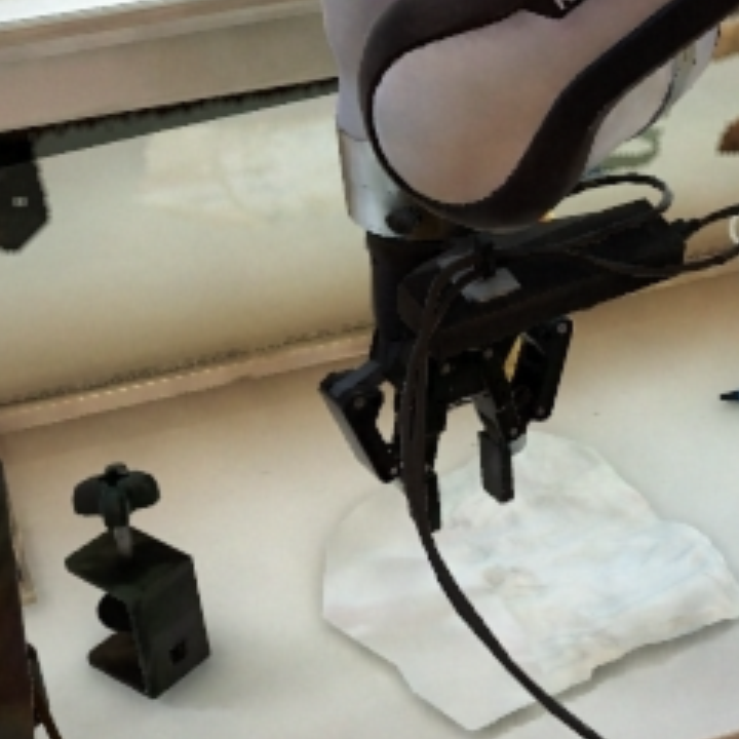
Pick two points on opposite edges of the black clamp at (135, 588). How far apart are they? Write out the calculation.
Actual size ≈ 13.2 cm
Edge pixels: (105, 465), (161, 695)
Size in pixels = √((161 − 105)² + (695 − 465)²) = 237 px
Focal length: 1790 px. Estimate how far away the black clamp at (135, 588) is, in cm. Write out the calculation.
Distance from the camera = focal length × actual size / size in pixels = 1790 × 13.2 / 237 = 99.7 cm
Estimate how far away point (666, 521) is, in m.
1.090
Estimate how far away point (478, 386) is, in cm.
91.7
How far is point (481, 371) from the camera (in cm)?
90.5
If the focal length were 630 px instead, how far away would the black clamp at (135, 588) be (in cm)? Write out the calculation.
Distance from the camera = focal length × actual size / size in pixels = 630 × 13.2 / 237 = 35.1 cm
